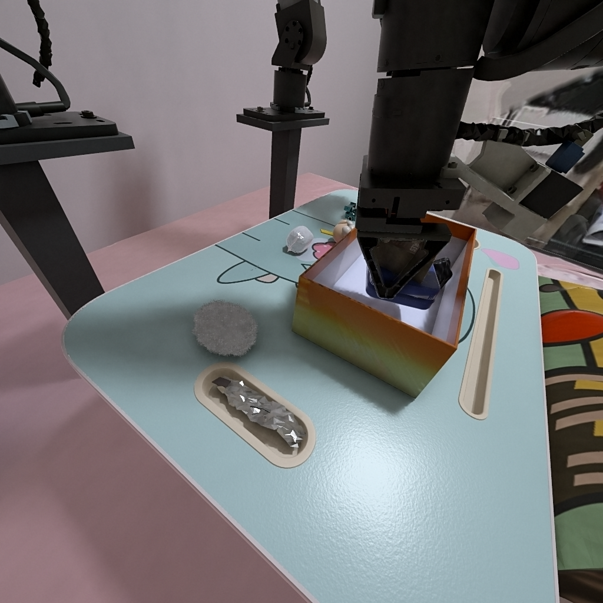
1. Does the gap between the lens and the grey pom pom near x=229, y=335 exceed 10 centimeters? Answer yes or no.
Yes.
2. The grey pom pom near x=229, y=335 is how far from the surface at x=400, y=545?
About 17.0 centimeters apart.
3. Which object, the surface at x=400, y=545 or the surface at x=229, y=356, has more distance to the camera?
The surface at x=229, y=356 is further.
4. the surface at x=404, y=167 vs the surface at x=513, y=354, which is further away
It would be the surface at x=513, y=354.
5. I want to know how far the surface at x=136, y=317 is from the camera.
The camera is 24.7 centimeters from the surface at x=136, y=317.
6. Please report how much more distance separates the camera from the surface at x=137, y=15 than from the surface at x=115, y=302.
28.7 centimeters more distance.
